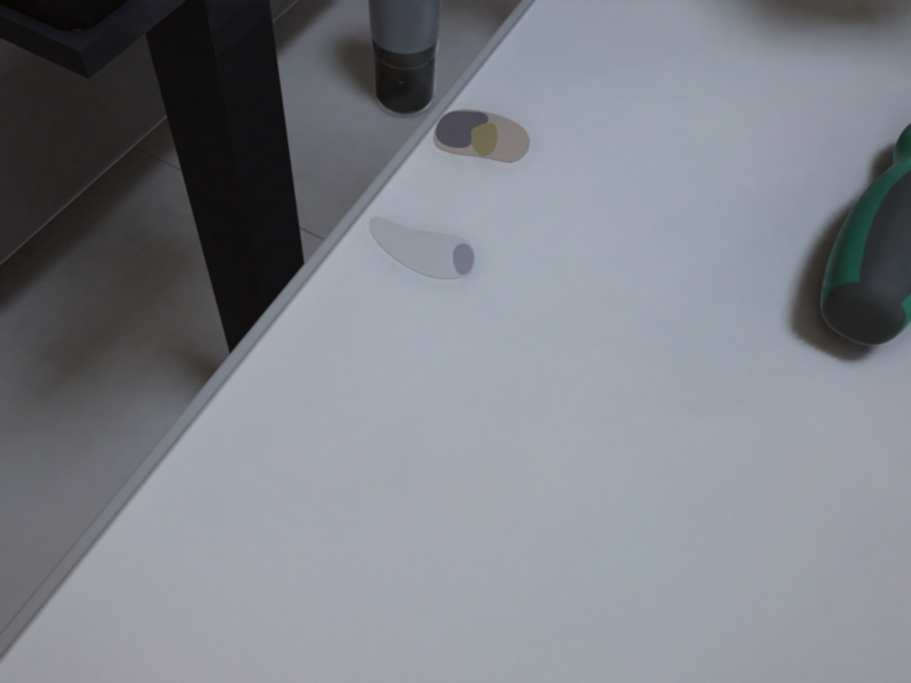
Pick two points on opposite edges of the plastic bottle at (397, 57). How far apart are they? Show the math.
Real size ~ 6.1 cm
Edge pixels: (373, 57), (436, 57)
Apparent size = 436 - 373 = 63 px
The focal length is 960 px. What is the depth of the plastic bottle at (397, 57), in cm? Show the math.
Distance = focal length * real size / apparent size = 960 * 6.1 / 63 = 93.0 cm
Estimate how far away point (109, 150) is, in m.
0.794
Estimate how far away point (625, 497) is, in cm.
26.6
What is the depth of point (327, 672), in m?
0.236
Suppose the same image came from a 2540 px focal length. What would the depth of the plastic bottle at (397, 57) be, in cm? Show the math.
Distance = focal length * real size / apparent size = 2540 * 6.1 / 63 = 245.9 cm
